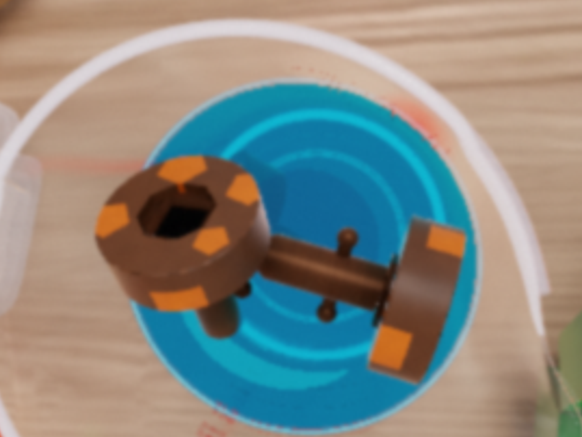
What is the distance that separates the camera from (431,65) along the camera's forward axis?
0.587 ft

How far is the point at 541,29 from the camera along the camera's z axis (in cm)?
17.3

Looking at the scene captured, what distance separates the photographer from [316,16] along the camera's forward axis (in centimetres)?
18.2

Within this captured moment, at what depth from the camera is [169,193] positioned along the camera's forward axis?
0.480 feet

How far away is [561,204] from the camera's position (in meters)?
0.18

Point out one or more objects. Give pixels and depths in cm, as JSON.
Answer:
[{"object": "brown wheel", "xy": [208, 243], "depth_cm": 13.2}]
